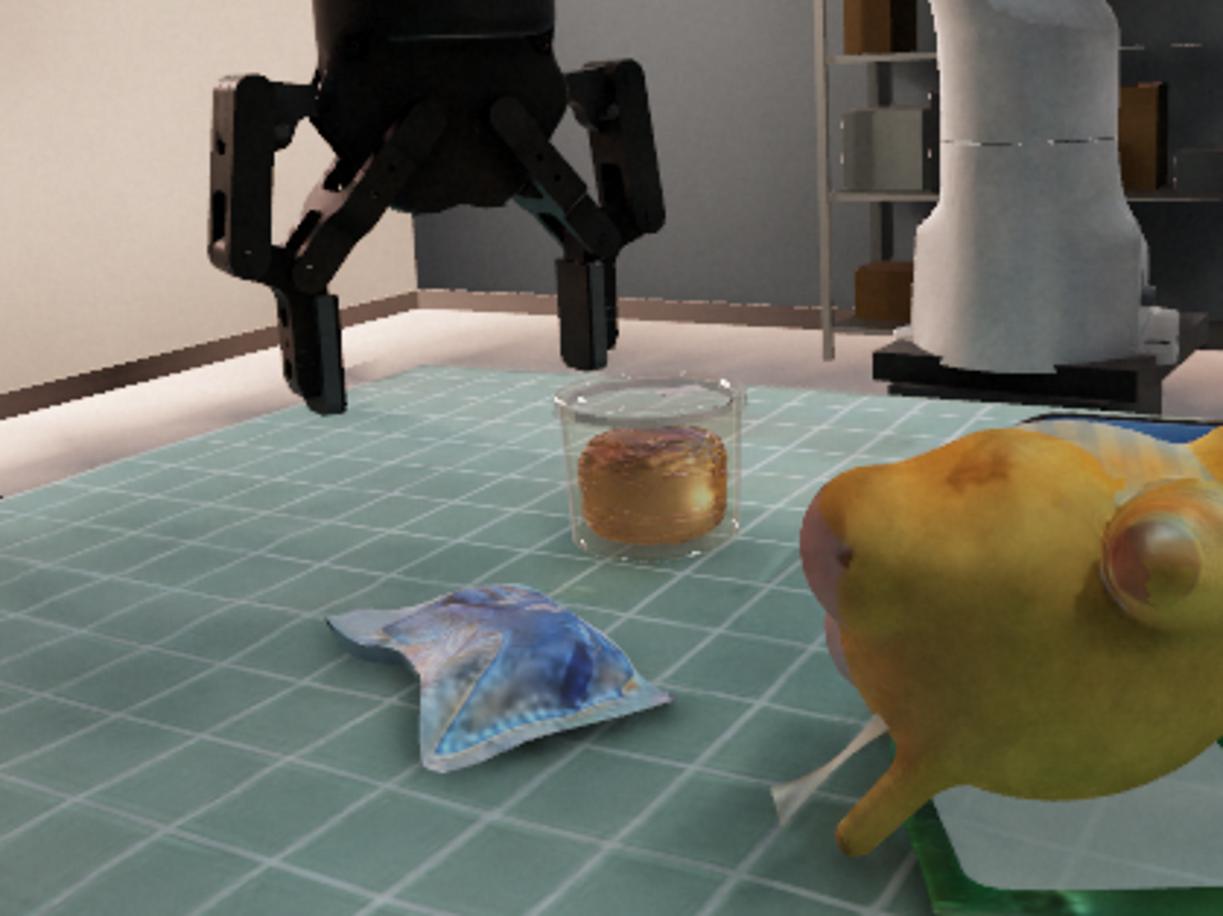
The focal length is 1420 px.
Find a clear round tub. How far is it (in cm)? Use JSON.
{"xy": [681, 476], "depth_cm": 59.2}
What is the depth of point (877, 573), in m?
0.343
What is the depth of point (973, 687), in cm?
34.2
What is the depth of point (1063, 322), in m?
0.868
